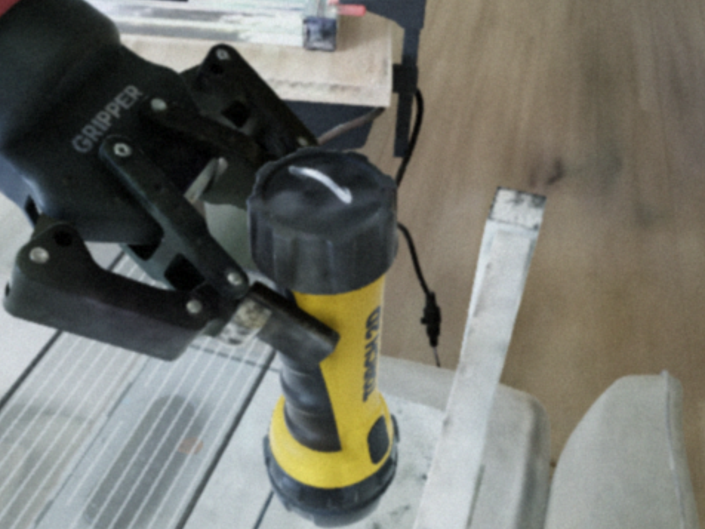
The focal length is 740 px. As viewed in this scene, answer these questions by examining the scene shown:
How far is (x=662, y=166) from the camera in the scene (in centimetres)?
197.3

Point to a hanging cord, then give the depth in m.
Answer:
[413,135], 0.981 m

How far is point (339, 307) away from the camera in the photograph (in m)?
0.266

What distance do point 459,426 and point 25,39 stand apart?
0.701ft

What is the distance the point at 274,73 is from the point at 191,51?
104 millimetres

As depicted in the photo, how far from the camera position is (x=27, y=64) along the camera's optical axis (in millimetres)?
235

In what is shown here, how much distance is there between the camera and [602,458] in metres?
0.701

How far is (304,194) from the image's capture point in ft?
0.838

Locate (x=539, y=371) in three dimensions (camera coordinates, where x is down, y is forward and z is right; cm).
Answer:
(21.1, 144.8, 37.1)

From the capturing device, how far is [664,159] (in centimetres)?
199.9

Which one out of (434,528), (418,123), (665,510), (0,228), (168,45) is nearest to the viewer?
(434,528)

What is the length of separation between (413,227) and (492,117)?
55.4 centimetres

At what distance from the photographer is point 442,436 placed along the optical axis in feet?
1.008

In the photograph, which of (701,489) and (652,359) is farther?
(652,359)

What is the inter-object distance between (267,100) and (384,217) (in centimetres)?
9.1

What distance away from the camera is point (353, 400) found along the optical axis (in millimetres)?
314

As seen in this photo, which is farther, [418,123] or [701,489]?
[701,489]

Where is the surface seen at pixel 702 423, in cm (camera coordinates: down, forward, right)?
(30.1, 136.8, 66.5)
